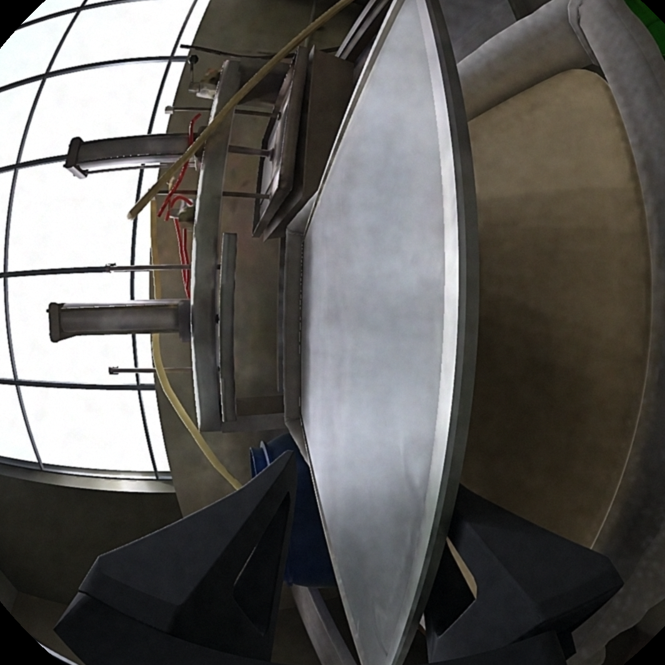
please estimate depth for the steel press plate @ (266,204)
Answer in cm.
Answer: 74.5 cm
How much distance separates the camera from the yellow hose @ (324,19)? Answer in cm.
Answer: 37.8 cm
Now determine: the flat metal plate @ (405,131) or the steel press beam @ (205,266), which is farther from the camera?
Answer: the steel press beam
Nearer to camera: the surface at (535,330), or the surface at (654,238)?
Answer: the surface at (654,238)
Find the distance between the surface at (405,420) and the camera. Answer in cm.
Answer: 7.9 cm
